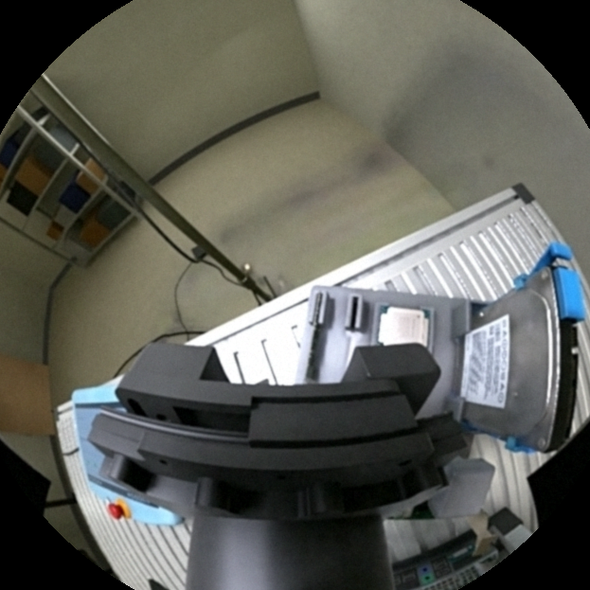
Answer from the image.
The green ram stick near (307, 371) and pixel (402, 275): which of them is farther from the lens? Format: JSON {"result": "pixel (402, 275)"}
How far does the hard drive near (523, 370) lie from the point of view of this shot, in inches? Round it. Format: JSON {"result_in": 3}
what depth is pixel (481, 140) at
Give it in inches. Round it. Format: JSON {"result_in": 23}
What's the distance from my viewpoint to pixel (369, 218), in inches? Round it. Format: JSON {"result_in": 44}
